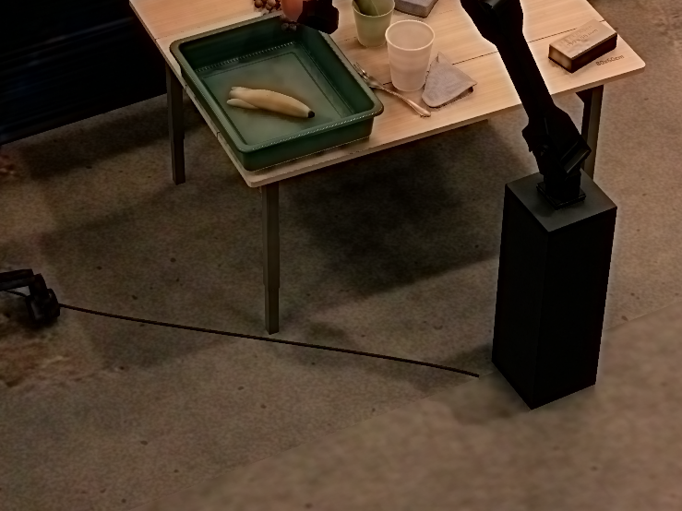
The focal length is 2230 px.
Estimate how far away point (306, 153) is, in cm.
393.2
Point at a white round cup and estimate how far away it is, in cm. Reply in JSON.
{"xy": [417, 41], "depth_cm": 408.2}
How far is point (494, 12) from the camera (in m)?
3.68
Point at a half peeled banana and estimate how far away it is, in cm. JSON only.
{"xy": [256, 96], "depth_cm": 401.7}
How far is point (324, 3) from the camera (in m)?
3.89
